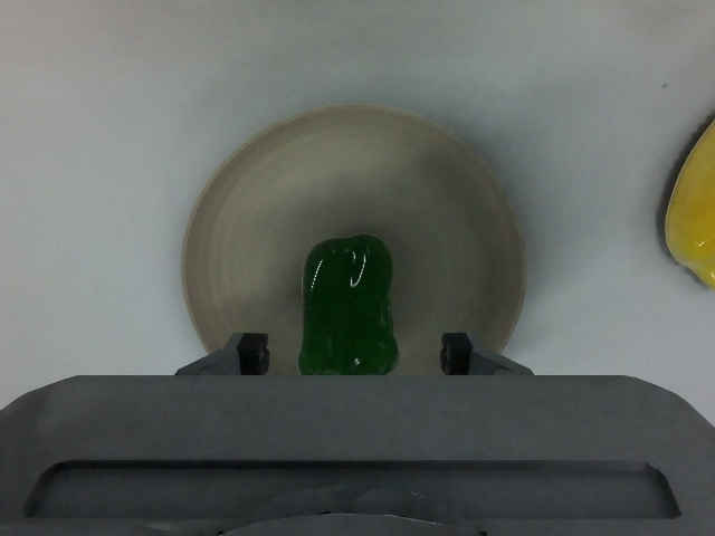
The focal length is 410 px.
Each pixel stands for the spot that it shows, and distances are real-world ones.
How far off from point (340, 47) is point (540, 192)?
16.1 centimetres

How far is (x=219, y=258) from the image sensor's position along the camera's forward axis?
0.29 meters

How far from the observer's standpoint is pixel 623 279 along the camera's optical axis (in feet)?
0.98

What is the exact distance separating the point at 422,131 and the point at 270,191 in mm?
105

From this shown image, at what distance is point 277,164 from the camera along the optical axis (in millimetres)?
265

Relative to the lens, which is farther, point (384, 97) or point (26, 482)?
point (384, 97)

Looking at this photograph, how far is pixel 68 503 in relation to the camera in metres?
0.09

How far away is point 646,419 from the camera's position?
113mm

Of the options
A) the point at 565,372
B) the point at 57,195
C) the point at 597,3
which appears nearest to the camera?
the point at 597,3

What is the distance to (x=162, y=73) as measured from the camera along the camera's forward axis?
256mm

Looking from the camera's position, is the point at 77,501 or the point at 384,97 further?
the point at 384,97

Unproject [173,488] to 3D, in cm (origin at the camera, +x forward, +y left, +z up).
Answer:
(9.4, 4.2, -5.1)

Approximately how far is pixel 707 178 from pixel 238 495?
301 mm

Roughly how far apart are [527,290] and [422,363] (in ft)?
0.31

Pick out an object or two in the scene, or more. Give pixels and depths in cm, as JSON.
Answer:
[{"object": "green pepper", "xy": [354, 325], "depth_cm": 24.4}]

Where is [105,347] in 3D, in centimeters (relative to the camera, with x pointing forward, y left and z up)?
(31.8, 19.5, -6.2)

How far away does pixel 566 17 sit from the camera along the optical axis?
0.25 meters

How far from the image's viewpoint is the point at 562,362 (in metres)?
0.32
